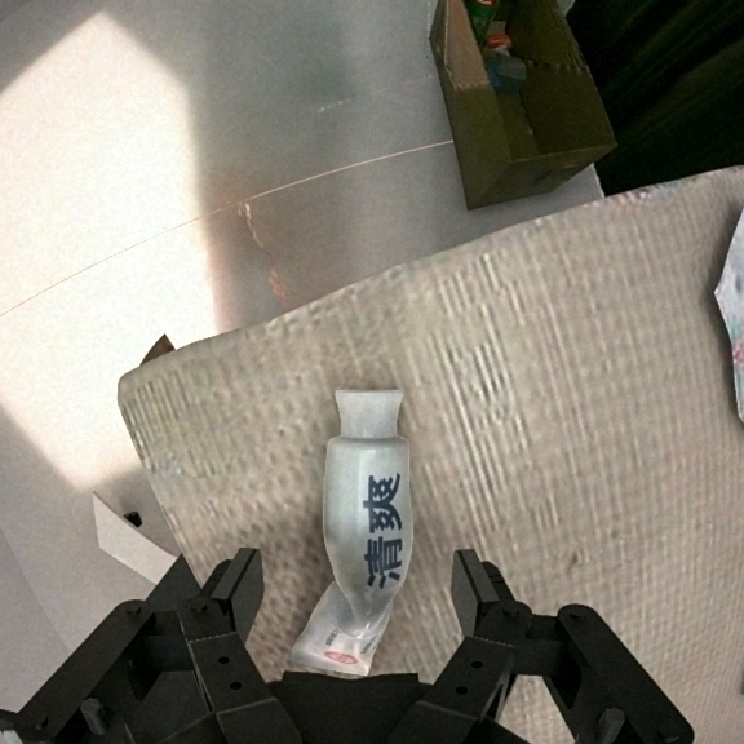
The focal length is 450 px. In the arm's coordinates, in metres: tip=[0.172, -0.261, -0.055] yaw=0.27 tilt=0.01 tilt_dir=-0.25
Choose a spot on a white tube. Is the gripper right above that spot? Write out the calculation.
White tube: at (340, 619)
Where the gripper would land: (357, 549)
Offset right in the picture ≈ -0.009 m
Offset up in the picture ≈ -0.039 m
Picture right, in the arm's axes = (cos(yaw), sin(yaw)) = (cos(0.27), sin(0.27)) = (0.964, 0.267)
Picture up, in the arm's axes = (-sin(yaw), cos(yaw)) = (-0.267, 0.964)
Move = offset right · picture right + offset up · picture up = -0.009 · (0.964, 0.267) + (-0.039) · (-0.267, 0.964) = (0.002, -0.040) m
New position = tip + move = (0.172, -0.261) + (0.002, -0.040) = (0.174, -0.301) m
Length of the move = √(0.002² + (-0.040)²) = 0.040 m
Lined up (within 0.02 m)? 0.040 ≥ 0.02, so no
